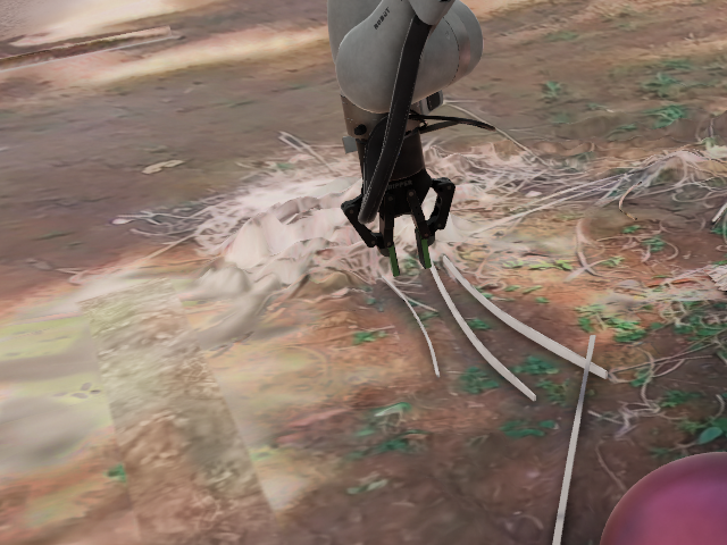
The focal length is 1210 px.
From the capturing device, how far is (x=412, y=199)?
4.663ft

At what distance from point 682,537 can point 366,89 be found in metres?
0.57

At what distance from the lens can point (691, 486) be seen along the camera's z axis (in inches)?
34.90

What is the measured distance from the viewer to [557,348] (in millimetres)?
1377

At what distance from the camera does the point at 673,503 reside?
0.88 metres

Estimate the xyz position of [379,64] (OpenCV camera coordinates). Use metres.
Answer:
(0.016, -0.207, 1.205)

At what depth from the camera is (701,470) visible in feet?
2.95

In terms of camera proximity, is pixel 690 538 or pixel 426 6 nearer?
pixel 690 538

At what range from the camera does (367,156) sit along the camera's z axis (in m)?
1.36

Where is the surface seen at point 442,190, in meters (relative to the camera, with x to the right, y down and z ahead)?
(0.093, -0.097, 1.433)

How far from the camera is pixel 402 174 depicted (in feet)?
4.55

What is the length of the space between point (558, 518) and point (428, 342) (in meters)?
0.36

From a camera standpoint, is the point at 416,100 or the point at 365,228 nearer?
the point at 416,100

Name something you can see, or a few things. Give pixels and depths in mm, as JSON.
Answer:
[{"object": "long pale slivers", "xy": [578, 361], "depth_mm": 1350}, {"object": "pale stick", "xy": [569, 460], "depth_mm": 1186}]

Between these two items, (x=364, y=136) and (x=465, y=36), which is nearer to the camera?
(x=465, y=36)

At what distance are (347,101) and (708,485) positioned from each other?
2.149 feet

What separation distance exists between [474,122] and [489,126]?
0.073 feet

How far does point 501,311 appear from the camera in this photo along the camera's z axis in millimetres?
1474
